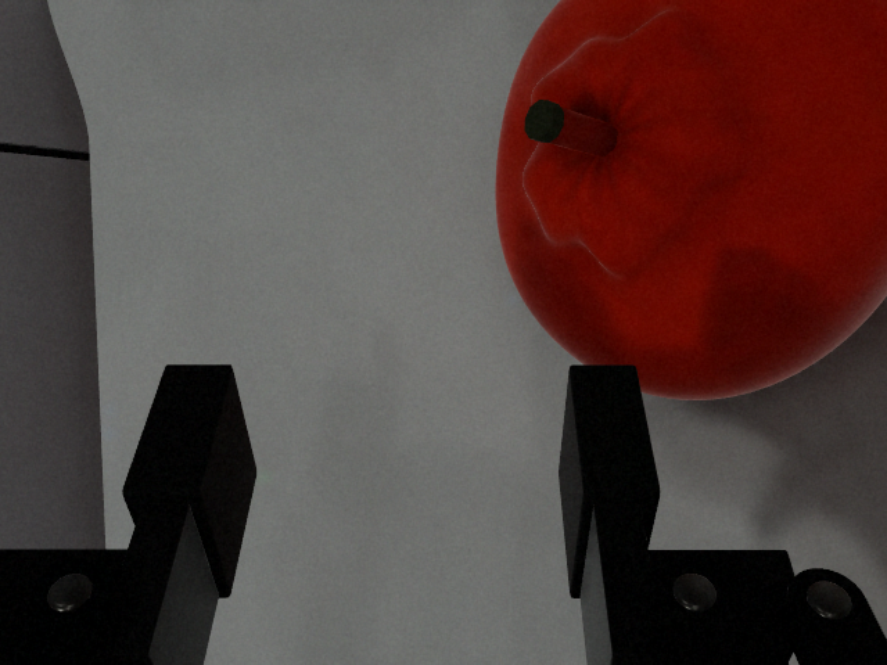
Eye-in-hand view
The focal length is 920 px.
Sideways move to line up with point [814, 155], please.
Answer: right: 5.6 centimeters
Measure the gap from the fingertips to point [451, 651].
Answer: 17.3 centimeters
Which way must you shift to be aligned with point [259, 49]: left or right?
Answer: left
Is point [259, 49] still farther away than 9.3 centimeters along the line the tool tip is pointing? Return a boolean.
Answer: true
Compute the distance along the gripper's forward axis from the finger tips to point [814, 155].
Answer: 4.7 centimeters
